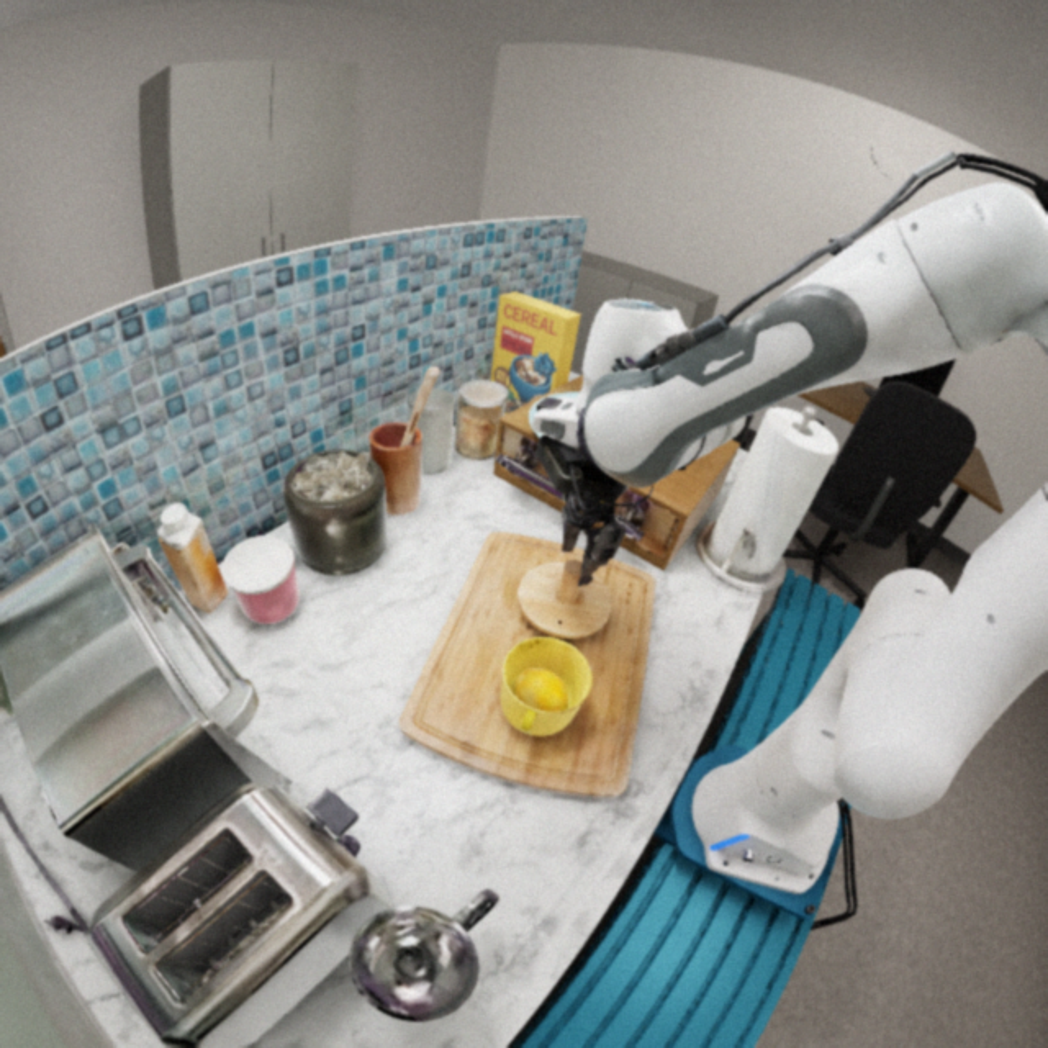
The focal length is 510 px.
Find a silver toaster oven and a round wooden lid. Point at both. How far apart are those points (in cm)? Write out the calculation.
Silver toaster oven: at (130, 758), depth ≈ 31.7 cm
Round wooden lid: at (565, 616), depth ≈ 73.7 cm
Offset across the image ≈ 40.6 cm
Depth offset = 73.7 - 31.7 = 42.0 cm
Total distance = √(offset across the image² + depth offset²) = √(40.6² + 42.0²) = 58.4 cm
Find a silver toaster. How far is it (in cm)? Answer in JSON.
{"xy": [213, 932], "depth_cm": 27.6}
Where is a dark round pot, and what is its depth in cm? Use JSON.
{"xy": [334, 528], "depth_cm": 72.0}
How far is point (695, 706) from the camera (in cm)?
69.1
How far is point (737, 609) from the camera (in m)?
0.84
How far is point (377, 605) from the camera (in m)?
0.76
